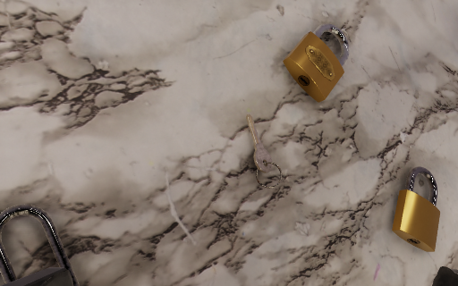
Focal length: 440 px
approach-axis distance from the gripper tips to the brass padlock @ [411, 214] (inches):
5.8
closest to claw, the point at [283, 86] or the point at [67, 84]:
point at [67, 84]
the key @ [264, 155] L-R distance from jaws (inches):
right: 0.6
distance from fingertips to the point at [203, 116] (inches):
6.1
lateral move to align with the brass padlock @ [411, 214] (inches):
right: 4.6
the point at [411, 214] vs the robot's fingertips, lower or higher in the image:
higher
